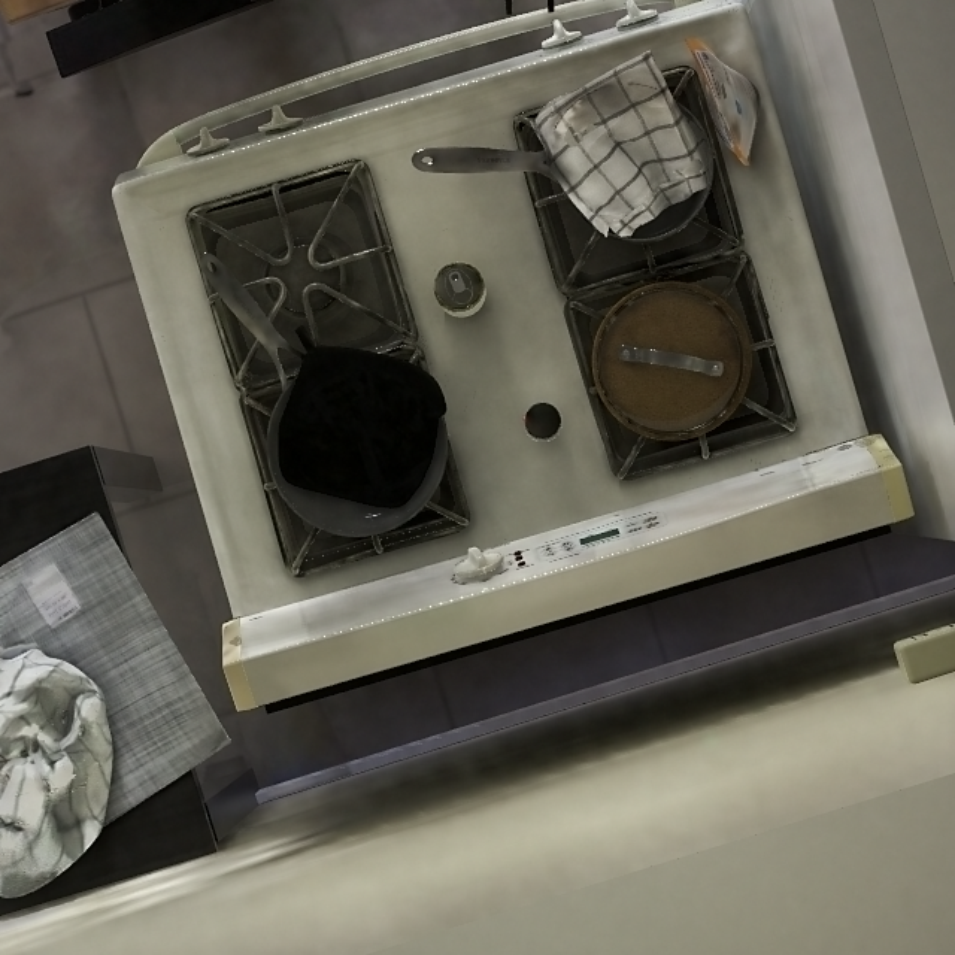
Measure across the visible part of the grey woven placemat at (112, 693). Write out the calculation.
Physical span ≈ 32.2 cm
Edges: (29, 550), (165, 784)
Span in pixels = sqrt((165 - 29)^2 + (784 - 550)^2) = 271 px
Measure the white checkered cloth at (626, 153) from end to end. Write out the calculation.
Physical span ≈ 16.6 cm
Edges: (584, 85), (661, 210)
Span in pixels = sqrt((661 - 584)^2 + (210 - 85)^2) = 147 px
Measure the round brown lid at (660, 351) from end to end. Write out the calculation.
Physical span ≈ 16.7 cm
Edges: (618, 308), (722, 413)
Span in pixels = sqrt((722 - 618)^2 + (413 - 308)^2) = 148 px
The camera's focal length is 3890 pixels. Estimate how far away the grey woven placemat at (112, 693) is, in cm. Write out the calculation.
Distance from the camera = focal length * physical span / span in pixels = 3890 * 32.2 / 271 = 462.2 cm
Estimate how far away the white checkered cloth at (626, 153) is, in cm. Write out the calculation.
Distance from the camera = focal length * physical span / span in pixels = 3890 * 16.6 / 147 = 439.3 cm
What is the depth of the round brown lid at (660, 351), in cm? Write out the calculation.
Distance from the camera = focal length * physical span / span in pixels = 3890 * 16.7 / 148 = 438.9 cm
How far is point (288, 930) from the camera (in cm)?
333.6
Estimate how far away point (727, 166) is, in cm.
445.6
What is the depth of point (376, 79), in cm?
536.9
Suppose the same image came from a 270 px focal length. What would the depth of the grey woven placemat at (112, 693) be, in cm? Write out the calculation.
Distance from the camera = focal length * physical span / span in pixels = 270 * 32.2 / 271 = 32.1 cm
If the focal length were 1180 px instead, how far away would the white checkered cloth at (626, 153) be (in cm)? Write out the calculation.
Distance from the camera = focal length * physical span / span in pixels = 1180 * 16.6 / 147 = 133.3 cm
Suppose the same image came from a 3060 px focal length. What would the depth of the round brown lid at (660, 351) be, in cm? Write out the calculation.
Distance from the camera = focal length * physical span / span in pixels = 3060 * 16.7 / 148 = 345.3 cm
